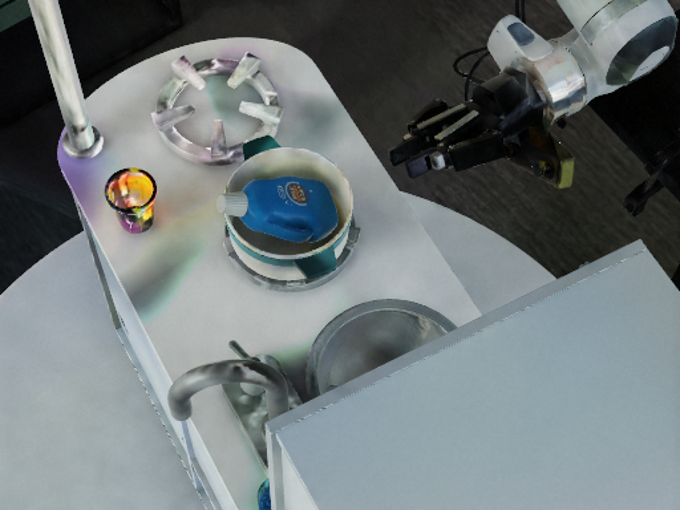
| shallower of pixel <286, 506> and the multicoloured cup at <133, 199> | pixel <286, 506> |
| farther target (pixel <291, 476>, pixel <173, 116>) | pixel <173, 116> |
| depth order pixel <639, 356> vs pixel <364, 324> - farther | pixel <364, 324> |
